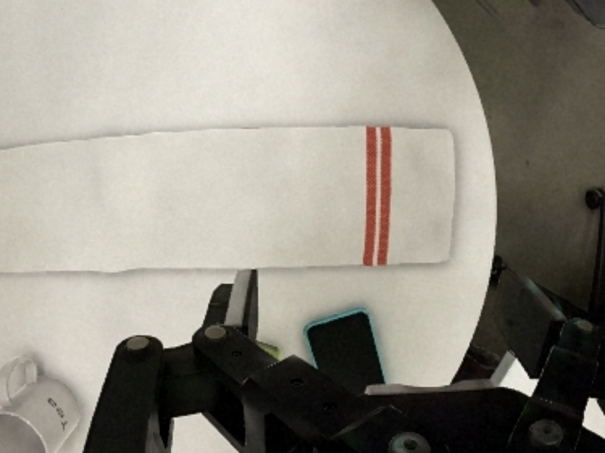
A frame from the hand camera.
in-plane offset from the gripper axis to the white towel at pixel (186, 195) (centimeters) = 13 left and 6 down
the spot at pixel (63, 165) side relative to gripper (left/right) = left
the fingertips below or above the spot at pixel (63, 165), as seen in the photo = below
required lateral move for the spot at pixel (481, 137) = right
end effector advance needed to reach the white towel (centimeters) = 29
